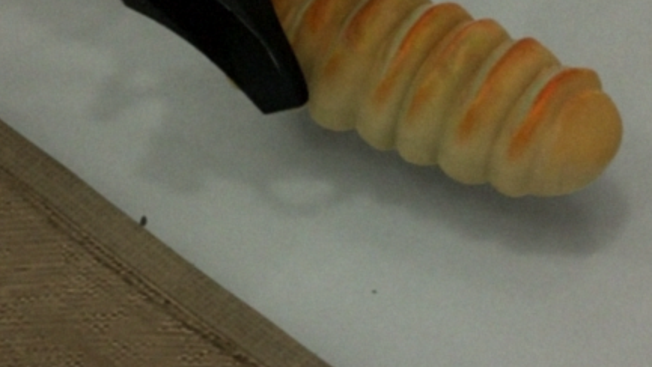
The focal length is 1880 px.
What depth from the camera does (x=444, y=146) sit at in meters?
0.657

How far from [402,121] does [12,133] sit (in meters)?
0.136

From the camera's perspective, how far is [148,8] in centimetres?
65.9

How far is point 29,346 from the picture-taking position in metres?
0.569

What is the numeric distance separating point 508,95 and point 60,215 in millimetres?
161

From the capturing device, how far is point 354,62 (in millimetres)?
666

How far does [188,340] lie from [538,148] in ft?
0.488

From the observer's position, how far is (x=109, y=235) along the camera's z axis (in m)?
0.600

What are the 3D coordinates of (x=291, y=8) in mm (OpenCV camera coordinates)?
(-13, -64, 683)

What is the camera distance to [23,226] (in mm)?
604

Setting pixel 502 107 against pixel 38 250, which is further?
pixel 502 107

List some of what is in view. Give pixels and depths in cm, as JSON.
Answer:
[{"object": "long bread", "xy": [553, 119], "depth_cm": 64.8}]

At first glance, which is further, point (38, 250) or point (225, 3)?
point (225, 3)

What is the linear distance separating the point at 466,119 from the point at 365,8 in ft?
0.192

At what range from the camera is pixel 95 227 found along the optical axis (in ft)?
1.975

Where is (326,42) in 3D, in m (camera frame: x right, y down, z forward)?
(0.000, -0.050, 0.673)

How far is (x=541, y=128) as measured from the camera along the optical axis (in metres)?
0.646
